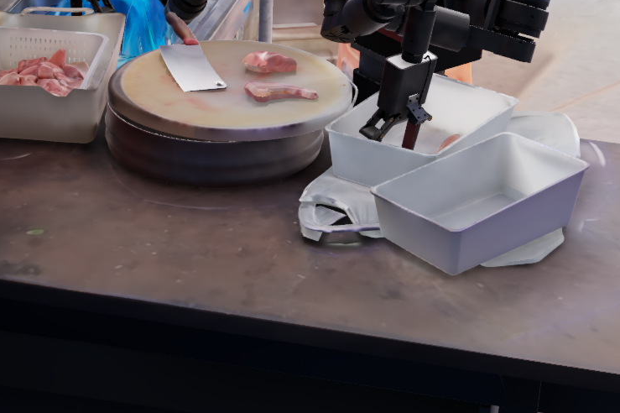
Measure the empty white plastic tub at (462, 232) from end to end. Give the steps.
Actual size ≈ 35.5 cm
Opposite edges: (390, 240), (582, 159)
Size in the image = √((582 - 390)² + (240 - 159)²) = 208 px
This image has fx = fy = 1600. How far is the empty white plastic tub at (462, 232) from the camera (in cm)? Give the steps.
Distance = focal length · actual size / size in the image = 1600 · 35.5 / 208 = 273.1 cm
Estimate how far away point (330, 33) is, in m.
2.943
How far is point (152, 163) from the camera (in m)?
2.802
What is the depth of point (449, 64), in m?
3.361
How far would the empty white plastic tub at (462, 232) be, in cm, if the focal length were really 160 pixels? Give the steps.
Distance = focal length · actual size / size in the image = 160 · 35.5 / 208 = 27.3 cm
